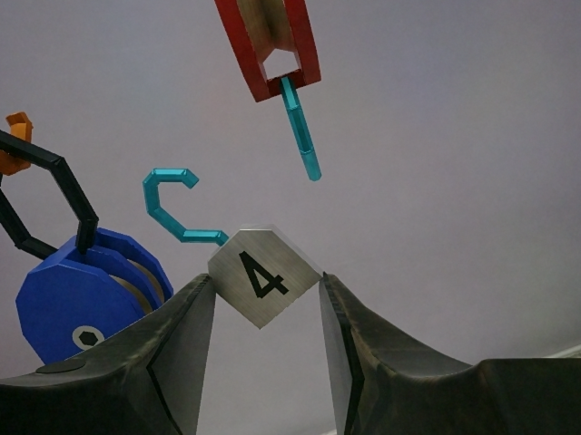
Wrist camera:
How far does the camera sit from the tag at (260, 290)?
144 millimeters
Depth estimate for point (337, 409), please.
115 millimeters
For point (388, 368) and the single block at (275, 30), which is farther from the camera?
The single block at (275, 30)
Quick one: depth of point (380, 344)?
83 millimeters
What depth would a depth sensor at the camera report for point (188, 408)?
111 millimeters
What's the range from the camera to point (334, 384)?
117 millimeters
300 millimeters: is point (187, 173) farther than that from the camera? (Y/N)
N
